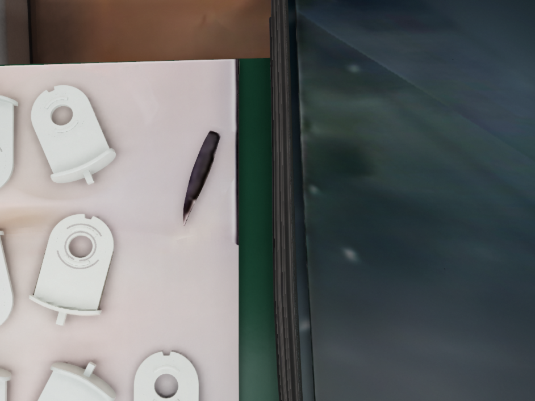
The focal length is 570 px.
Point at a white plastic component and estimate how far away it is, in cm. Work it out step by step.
Pixel: (61, 289)
Edge pixels: (60, 325), (83, 214)
Size in pixels = sqrt((83 - 60)^2 + (325 - 214)^2) = 113 px
Physical size: about 9.7 cm
Depth = focal length * physical size / size in pixels = 570 * 9.7 / 113 = 48.9 cm
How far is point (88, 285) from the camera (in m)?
0.48
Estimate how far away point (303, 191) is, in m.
0.34
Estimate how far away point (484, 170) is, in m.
0.34
